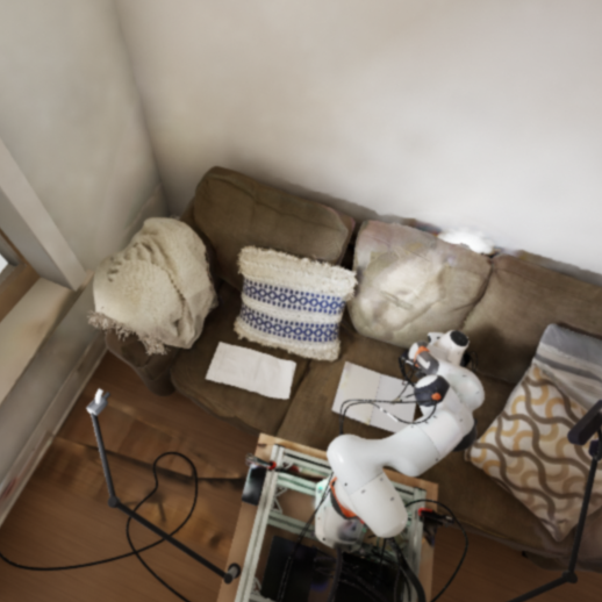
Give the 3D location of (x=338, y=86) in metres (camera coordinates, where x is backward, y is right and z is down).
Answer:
(-1.599, 0.127, -0.741)

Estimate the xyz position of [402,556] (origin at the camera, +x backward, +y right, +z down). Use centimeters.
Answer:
(-152.2, 29.0, 74.2)

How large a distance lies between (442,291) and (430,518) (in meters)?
0.79

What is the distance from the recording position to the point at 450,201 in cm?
192.7

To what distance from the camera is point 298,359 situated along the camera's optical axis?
2110 mm

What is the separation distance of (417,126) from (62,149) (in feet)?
4.13

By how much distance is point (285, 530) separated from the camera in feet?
5.20

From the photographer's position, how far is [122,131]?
75.11 inches

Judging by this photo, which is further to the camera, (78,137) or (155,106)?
(155,106)

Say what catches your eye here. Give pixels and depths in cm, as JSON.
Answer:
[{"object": "white towel", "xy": [226, 368], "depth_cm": 201.3}, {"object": "cream fringed fabric", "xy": [172, 291], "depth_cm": 191.4}]

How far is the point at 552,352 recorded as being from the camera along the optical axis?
6.124 feet

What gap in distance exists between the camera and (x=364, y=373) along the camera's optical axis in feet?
6.85

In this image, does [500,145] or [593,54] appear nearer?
[593,54]

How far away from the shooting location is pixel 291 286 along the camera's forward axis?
6.362 ft

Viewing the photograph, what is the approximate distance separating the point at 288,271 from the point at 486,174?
0.81 meters

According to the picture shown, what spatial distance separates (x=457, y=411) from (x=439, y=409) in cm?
7.1

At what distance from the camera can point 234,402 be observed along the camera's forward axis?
197.7 cm

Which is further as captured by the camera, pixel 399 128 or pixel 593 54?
pixel 399 128
